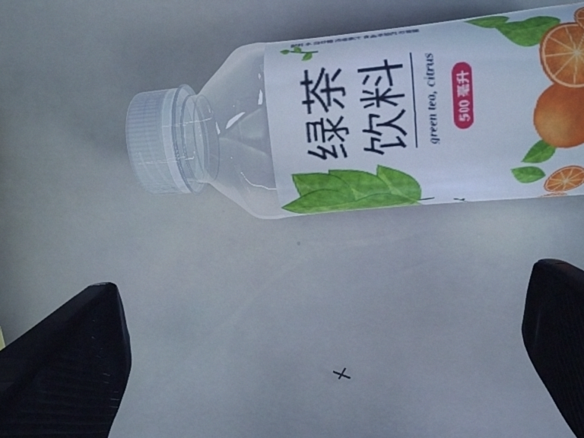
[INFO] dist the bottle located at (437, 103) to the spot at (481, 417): 15 centimeters
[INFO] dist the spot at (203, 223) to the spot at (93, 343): 14 centimeters
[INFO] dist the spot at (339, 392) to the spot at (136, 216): 12 centimeters
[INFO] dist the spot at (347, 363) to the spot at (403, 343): 3 centimeters
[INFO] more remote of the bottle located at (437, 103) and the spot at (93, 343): the bottle located at (437, 103)
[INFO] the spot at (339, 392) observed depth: 25 centimeters
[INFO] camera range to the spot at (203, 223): 24 centimeters
